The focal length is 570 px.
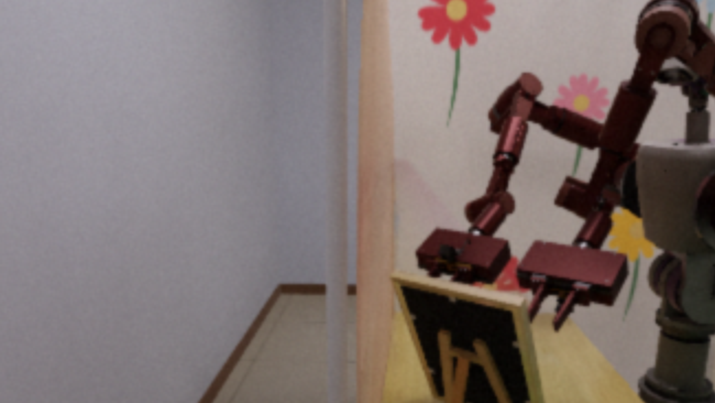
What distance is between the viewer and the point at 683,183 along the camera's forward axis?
1035 millimetres

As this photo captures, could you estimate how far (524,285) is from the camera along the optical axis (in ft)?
3.153

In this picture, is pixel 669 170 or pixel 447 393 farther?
pixel 669 170

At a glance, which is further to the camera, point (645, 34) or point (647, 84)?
point (647, 84)

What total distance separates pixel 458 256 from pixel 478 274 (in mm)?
51

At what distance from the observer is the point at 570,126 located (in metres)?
1.428

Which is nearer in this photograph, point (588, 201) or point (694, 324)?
point (588, 201)

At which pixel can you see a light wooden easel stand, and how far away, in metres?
(456, 397), 0.886 metres

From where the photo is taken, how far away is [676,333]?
45.36 inches

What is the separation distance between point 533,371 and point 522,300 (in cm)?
14.0

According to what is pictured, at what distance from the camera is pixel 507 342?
0.834m

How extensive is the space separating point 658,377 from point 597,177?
52.7cm

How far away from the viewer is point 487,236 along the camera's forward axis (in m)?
1.064

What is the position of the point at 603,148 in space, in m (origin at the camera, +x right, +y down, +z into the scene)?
(0.438, -0.093, 0.983)

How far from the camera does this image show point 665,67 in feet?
3.620

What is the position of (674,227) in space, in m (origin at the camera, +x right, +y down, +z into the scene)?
(0.627, 0.051, 1.075)

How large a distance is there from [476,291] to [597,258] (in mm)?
240

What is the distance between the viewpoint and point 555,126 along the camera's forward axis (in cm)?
143.2
